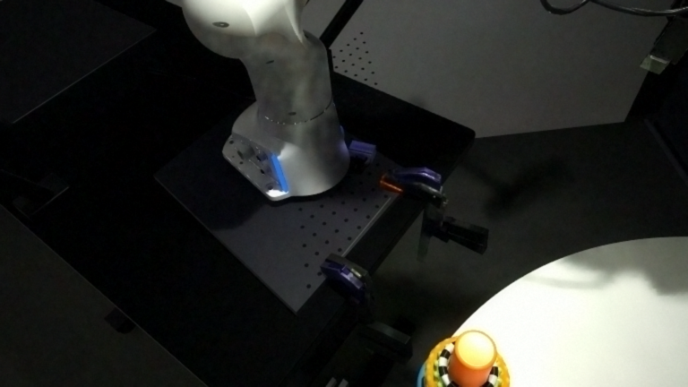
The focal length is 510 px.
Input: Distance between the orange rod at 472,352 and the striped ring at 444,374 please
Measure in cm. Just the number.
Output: 5.2
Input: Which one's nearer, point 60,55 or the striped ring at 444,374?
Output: striped ring at 444,374
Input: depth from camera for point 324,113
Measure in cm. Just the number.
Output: 72.7
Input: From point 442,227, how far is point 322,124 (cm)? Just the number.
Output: 31.0
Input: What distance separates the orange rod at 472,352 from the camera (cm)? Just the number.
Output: 47.7
